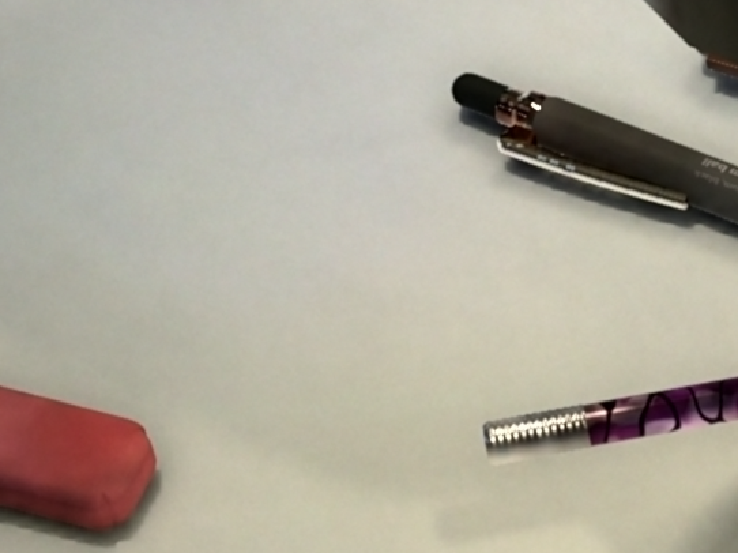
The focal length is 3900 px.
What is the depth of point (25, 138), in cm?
80.8
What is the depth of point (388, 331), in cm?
77.1
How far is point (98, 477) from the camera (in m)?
0.739
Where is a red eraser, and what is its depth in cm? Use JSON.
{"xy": [40, 439], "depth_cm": 74.5}
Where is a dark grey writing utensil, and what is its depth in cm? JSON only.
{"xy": [722, 187], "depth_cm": 77.6}
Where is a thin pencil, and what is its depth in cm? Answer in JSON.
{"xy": [673, 416], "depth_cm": 70.5}
